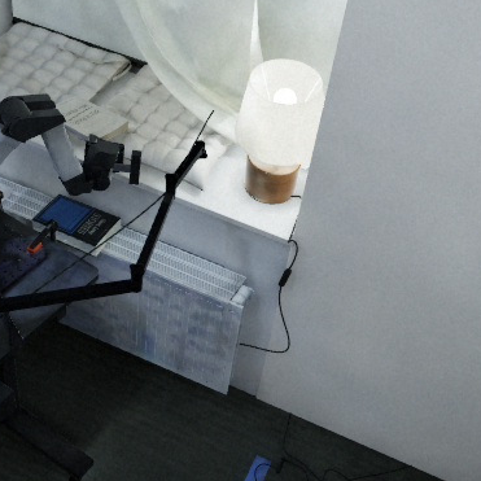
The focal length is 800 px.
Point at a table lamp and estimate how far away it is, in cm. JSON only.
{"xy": [288, 97], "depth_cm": 208.2}
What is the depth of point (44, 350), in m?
2.699
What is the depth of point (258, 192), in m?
2.233
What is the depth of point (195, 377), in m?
2.520
